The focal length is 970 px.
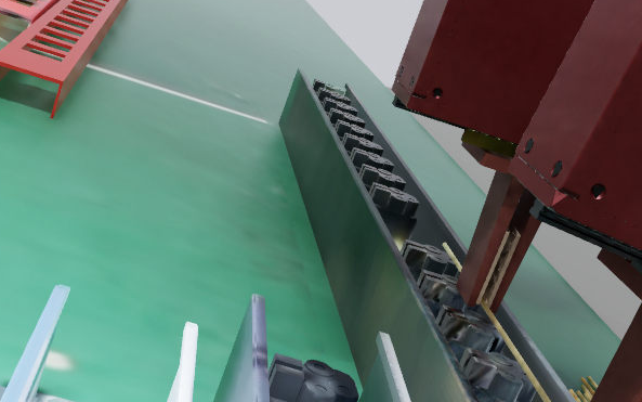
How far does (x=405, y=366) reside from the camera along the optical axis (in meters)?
0.444

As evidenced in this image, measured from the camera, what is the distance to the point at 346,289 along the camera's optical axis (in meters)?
0.575

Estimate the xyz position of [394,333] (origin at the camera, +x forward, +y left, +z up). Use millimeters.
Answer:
(472, -35, -64)

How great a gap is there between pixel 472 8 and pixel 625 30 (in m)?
0.139

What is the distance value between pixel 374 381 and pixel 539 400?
0.305 feet

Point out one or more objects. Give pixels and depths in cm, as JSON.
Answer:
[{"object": "red rail", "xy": [17, 61], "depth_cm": 74.5}]

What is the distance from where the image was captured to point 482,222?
1.524ft

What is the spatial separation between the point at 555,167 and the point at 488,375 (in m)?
0.145

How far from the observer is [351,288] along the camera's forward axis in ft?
1.860

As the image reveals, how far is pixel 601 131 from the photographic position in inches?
10.52

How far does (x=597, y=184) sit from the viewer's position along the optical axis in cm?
27.3

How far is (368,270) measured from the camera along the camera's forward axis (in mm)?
544

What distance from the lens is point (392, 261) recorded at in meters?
0.508

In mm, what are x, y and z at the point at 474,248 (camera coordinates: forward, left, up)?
(466, -73, -23)
